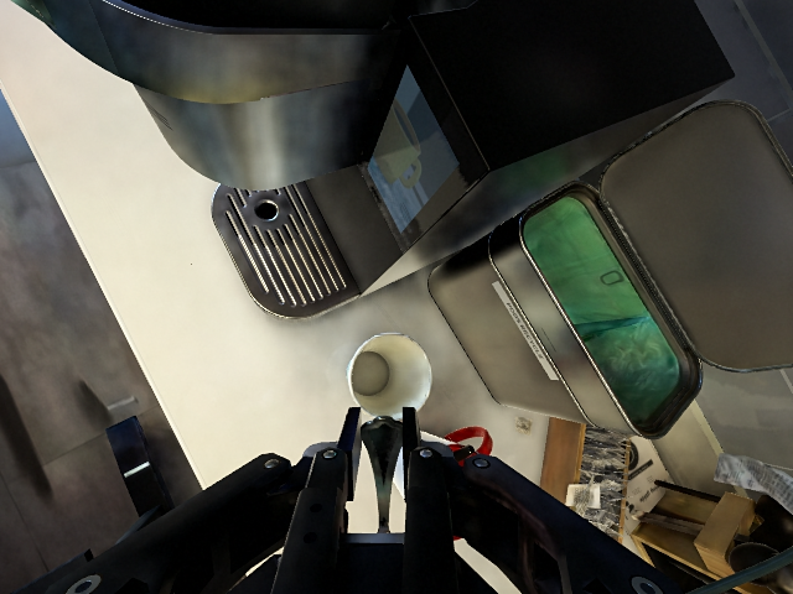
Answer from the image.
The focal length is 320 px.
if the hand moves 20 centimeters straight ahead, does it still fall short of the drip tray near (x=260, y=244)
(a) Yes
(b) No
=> a
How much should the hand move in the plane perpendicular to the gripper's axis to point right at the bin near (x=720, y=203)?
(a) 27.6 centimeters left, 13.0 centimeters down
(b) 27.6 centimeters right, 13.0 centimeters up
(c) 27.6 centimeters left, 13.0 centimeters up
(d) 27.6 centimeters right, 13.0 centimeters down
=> b
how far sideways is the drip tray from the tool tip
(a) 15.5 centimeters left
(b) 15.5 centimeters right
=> a
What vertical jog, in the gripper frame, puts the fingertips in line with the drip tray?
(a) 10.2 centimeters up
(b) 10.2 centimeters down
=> a
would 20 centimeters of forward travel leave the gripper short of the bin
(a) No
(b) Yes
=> a
